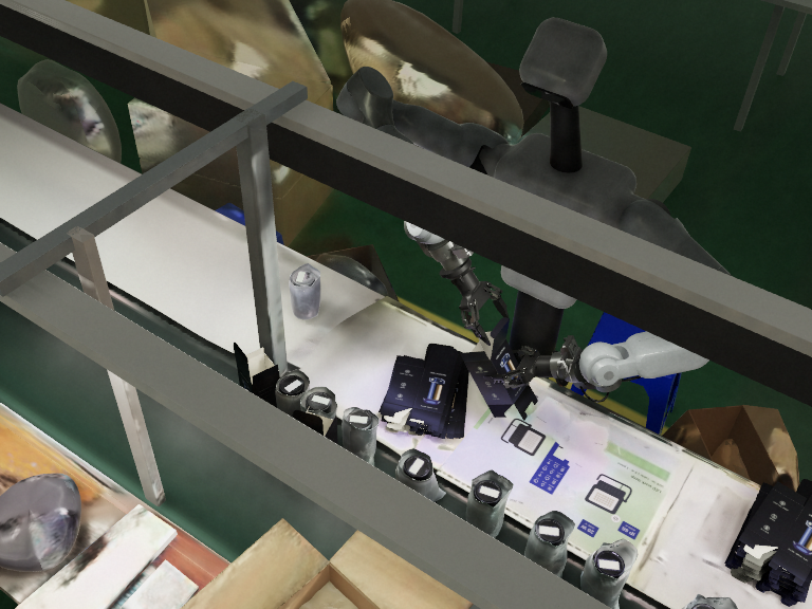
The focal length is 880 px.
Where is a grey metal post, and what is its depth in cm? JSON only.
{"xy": [270, 282], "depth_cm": 206.5}
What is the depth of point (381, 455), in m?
2.155
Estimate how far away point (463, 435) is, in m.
2.178
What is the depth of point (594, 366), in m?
1.887
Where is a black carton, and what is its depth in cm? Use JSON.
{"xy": [498, 393], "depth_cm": 209.5}
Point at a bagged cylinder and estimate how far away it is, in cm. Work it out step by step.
Pixel: (492, 512)
Edges: (468, 497), (505, 507)
Size in pixels = √((505 − 468)² + (507 − 497)²) = 38 px
Physical size ≈ 8.5 cm
Distance = focal length × physical size / size in pixels = 880 × 8.5 / 38 = 196.8 cm
